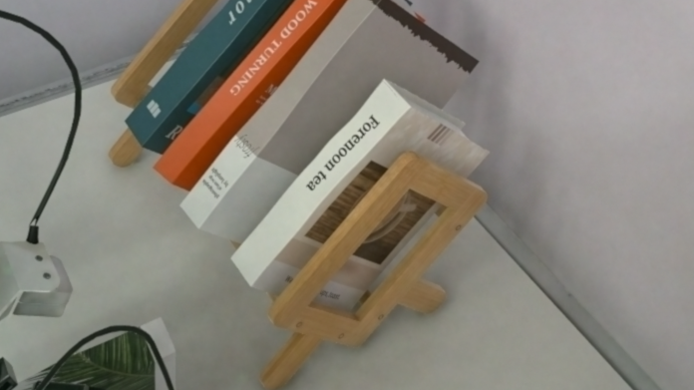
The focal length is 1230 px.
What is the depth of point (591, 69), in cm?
117.1
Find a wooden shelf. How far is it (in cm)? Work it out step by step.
Position in the image: (287, 316)
Endpoints: (265, 388), (469, 180)
Span in pixels = √((469 - 265)² + (388 - 180)²) = 291 px
Actual span ≈ 27.5 cm
Depth = focal length × actual span / span in pixels = 1230 × 27.5 / 291 = 116.2 cm
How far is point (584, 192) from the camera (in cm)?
124.3
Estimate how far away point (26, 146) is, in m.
1.405
